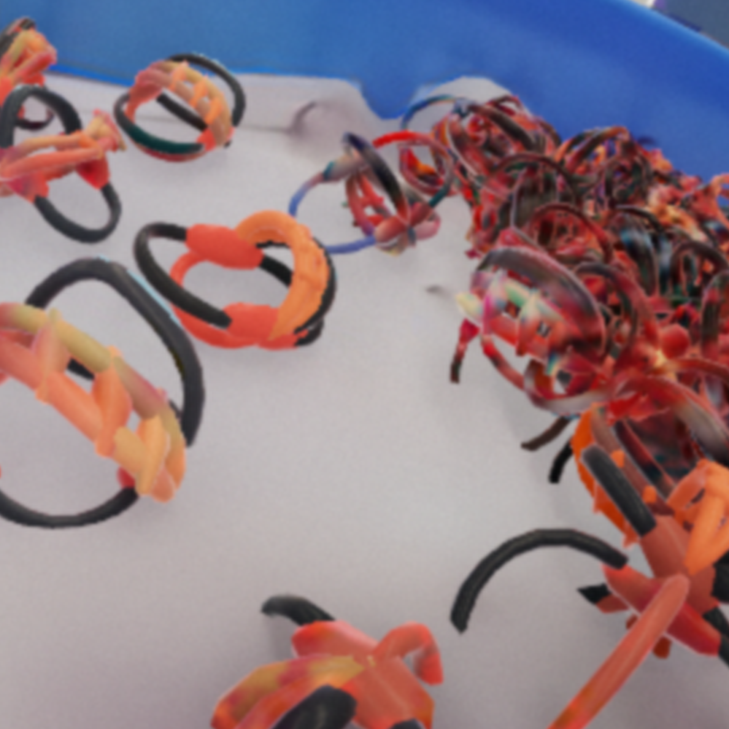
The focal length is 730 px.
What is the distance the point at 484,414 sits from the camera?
17.9cm

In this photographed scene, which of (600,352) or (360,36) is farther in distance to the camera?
(360,36)

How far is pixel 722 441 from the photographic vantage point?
0.129m

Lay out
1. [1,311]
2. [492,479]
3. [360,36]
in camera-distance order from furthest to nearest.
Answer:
[360,36] > [492,479] > [1,311]

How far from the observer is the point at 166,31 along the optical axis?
0.276 meters

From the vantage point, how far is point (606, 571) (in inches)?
4.71

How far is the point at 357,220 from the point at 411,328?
0.055m

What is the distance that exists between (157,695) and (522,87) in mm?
307

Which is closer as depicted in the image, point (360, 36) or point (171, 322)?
point (171, 322)

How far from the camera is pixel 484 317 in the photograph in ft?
0.525

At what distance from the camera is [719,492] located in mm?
118

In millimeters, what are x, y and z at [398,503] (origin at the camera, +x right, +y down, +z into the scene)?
(6, 27, 137)

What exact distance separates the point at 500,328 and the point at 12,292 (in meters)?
0.113

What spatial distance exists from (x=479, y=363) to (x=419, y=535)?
8.0 cm

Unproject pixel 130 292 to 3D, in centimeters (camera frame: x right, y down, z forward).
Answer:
(-3.8, -1.1, 11.5)

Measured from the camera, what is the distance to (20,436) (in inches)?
4.71

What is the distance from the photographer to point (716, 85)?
329mm

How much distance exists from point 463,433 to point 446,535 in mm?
40

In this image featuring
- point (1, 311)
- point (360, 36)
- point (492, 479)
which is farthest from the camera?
point (360, 36)

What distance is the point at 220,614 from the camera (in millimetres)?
95

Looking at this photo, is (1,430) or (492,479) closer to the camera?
(1,430)

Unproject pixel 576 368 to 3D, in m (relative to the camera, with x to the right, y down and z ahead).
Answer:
(0.047, 0.001, 0.155)

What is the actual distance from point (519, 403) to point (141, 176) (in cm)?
13.8
